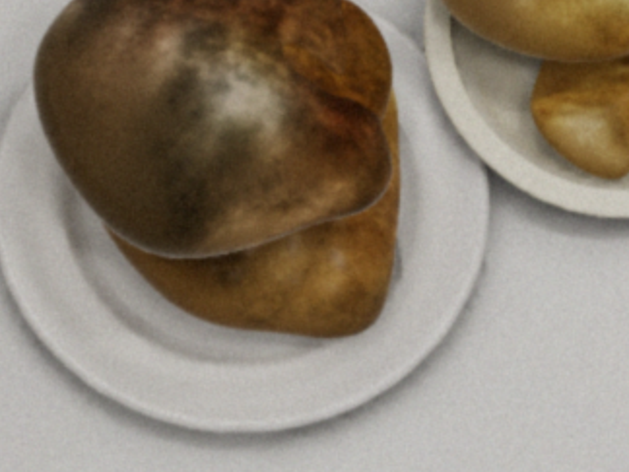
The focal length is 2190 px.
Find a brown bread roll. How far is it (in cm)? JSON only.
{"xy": [148, 78], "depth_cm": 76.4}
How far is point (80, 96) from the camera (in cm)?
77.6
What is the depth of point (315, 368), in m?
0.812
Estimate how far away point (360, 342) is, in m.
0.818
